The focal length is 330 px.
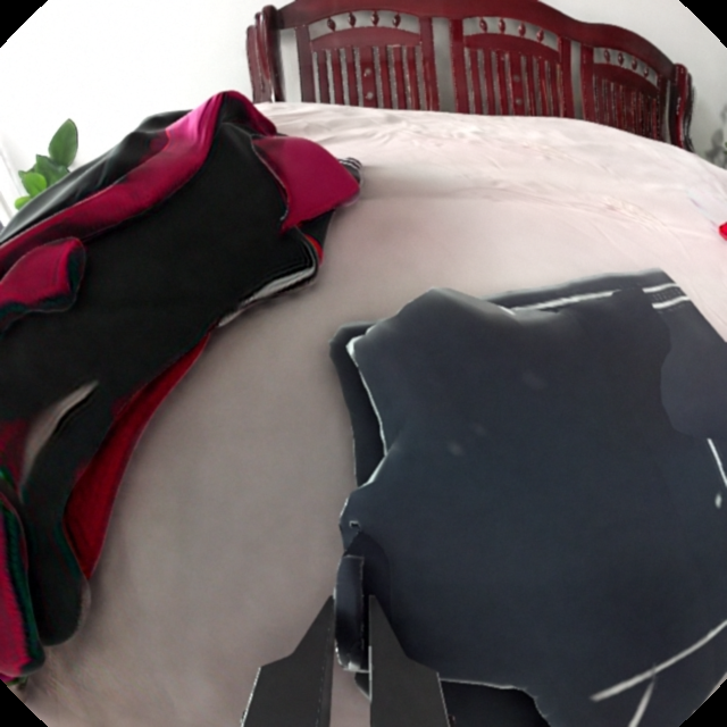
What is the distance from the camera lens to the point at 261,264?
206 mm

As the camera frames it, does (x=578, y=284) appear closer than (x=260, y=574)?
No

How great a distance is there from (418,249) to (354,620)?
25.3 cm

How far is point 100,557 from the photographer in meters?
0.116

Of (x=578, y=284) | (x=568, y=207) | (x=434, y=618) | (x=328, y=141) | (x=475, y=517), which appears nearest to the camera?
(x=434, y=618)

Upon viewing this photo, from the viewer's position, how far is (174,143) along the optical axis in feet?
0.669

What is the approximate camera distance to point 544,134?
0.622m

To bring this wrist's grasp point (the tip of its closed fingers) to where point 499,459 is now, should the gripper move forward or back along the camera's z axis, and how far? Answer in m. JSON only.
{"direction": "forward", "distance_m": 0.038}

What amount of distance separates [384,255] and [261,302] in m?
0.103

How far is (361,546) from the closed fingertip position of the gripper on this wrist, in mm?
16

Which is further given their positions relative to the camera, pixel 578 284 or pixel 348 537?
pixel 578 284

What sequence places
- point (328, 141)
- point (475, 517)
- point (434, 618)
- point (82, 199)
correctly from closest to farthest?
point (434, 618) < point (475, 517) < point (82, 199) < point (328, 141)

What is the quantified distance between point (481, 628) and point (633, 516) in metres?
0.086

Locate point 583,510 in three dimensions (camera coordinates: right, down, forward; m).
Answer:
(0.088, 0.059, 0.103)

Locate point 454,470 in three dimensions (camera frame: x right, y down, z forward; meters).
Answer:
(0.033, 0.039, 0.112)

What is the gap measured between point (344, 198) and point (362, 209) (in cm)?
3.4

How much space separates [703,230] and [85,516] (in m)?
0.800

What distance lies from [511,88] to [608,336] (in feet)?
3.633

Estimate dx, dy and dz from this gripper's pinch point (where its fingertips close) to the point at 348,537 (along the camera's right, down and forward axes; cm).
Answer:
(-0.2, -1.2, 1.4)

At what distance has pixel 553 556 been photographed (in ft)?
0.299

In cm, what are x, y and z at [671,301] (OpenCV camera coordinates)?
(25.6, -5.1, 18.7)

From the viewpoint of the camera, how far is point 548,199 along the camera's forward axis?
348 mm

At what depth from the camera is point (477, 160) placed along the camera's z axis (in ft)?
1.495

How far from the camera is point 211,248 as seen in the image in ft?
0.616

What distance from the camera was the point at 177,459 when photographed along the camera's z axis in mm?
154

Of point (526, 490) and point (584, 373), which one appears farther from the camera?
point (584, 373)

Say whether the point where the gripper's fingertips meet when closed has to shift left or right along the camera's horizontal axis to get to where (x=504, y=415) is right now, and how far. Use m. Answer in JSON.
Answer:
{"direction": "right", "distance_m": 0.062}
